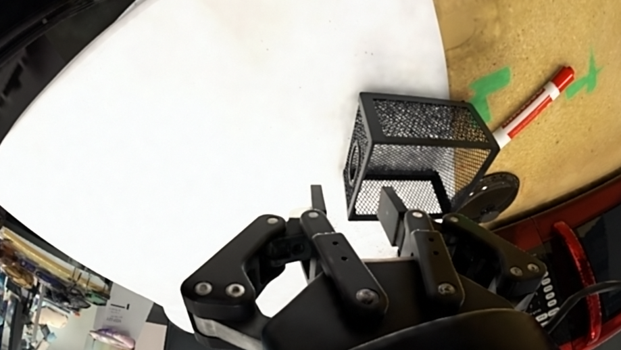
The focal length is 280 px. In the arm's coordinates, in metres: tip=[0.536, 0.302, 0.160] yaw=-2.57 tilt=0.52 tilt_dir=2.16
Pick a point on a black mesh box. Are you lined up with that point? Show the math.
Black mesh box: pixel (367, 99)
Where the gripper would land: (337, 110)
Offset right in the image ≈ 0.020 m
Offset up in the image ≈ 0.022 m
Image right, in the arm's axes = (cos(yaw), sin(yaw)) = (cos(-2.57), sin(-2.57)) = (-0.841, -0.541)
Image up, in the arm's axes = (-sin(yaw), cos(yaw)) = (0.541, -0.841)
Move = offset right * image right + offset up * image up = 0.020 * (-0.841, -0.541) + 0.022 * (0.541, -0.841) = (-0.005, -0.029) m
New position = tip + move = (0.536, 0.302) + (-0.005, -0.029) = (0.531, 0.273) m
Length of the move = sqrt((-0.005)^2 + (-0.029)^2) = 0.029 m
Lined up (within 0.02 m)? 0.029 >= 0.02, so no
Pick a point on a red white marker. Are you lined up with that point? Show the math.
Red white marker: pixel (543, 93)
Where the gripper would land: (337, 110)
Offset right in the image ≈ 0.208 m
Offset up in the image ≈ 0.049 m
Image right, in the arm's axes = (cos(yaw), sin(yaw)) = (cos(-2.57), sin(-2.57)) = (-0.841, -0.541)
Image up, in the arm's axes = (-sin(yaw), cos(yaw)) = (0.541, -0.841)
Move = offset right * image right + offset up * image up = 0.208 * (-0.841, -0.541) + 0.049 * (0.541, -0.841) = (-0.148, -0.154) m
New position = tip + move = (0.536, 0.302) + (-0.148, -0.154) = (0.388, 0.148) m
Length of the move = sqrt((-0.148)^2 + (-0.154)^2) = 0.214 m
Lined up (within 0.02 m)? 0.214 >= 0.02, so no
